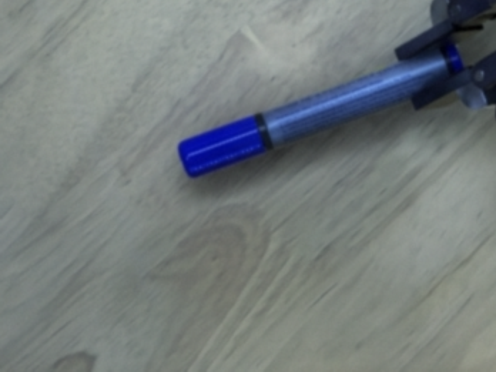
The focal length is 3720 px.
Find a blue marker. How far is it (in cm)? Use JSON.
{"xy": [345, 103], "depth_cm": 160.6}
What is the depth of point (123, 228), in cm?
162.3
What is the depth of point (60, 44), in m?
1.640
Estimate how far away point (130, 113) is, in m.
1.635
